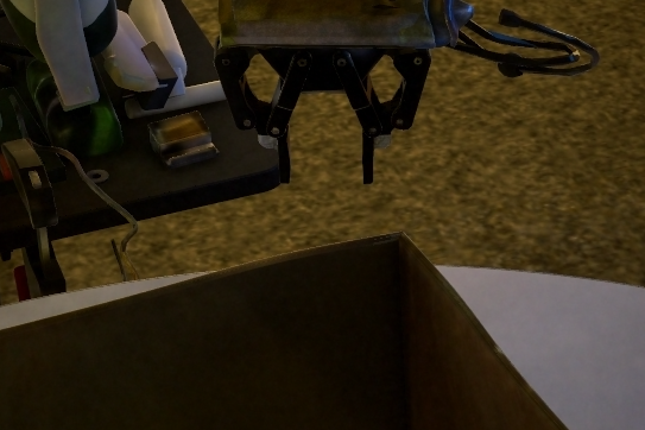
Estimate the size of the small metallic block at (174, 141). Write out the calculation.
True size ≈ 4.6 cm
Endpoints: (152, 148), (210, 132)
Size in pixels = √((210 - 152)² + (148 - 132)²) = 60 px
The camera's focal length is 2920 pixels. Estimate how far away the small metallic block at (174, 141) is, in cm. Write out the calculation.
Distance from the camera = focal length × true size / size in pixels = 2920 × 4.6 / 60 = 223.9 cm
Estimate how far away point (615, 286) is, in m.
2.12
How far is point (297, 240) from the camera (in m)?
3.49
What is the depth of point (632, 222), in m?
3.48
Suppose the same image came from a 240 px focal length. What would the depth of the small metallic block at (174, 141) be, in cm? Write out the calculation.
Distance from the camera = focal length × true size / size in pixels = 240 × 4.6 / 60 = 18.4 cm
